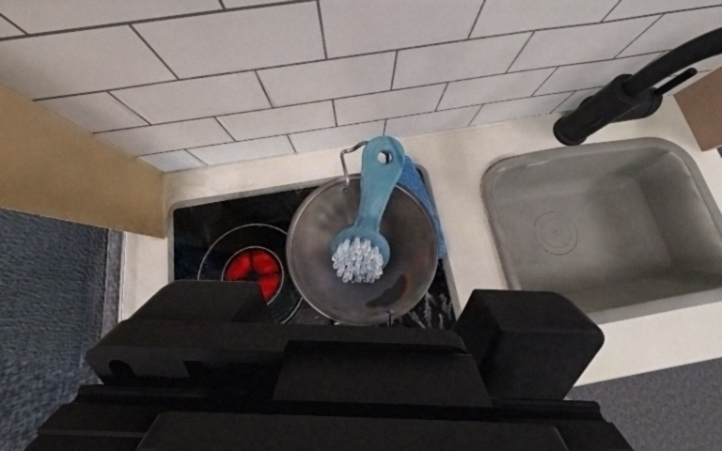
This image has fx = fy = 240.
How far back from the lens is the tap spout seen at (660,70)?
190 millimetres.
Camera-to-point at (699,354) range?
231 millimetres.
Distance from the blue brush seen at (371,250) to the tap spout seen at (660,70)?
266 millimetres.
